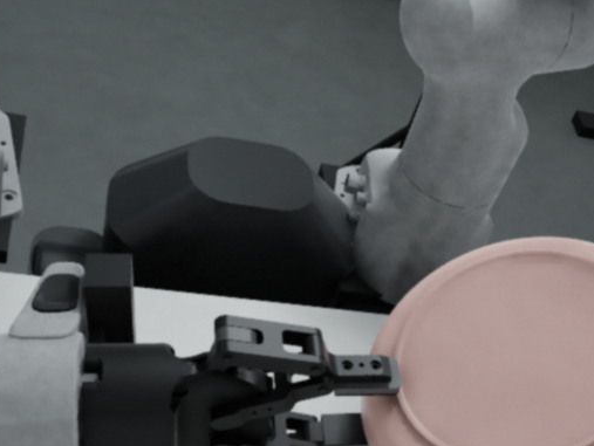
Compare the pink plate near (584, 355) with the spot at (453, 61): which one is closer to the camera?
The pink plate near (584, 355), it seems.
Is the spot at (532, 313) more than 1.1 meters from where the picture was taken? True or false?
false
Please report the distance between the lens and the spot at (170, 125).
It's 2.25 meters away.
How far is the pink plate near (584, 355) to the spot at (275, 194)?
0.53 meters
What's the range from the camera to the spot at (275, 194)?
Somewhere near 1.03 meters.
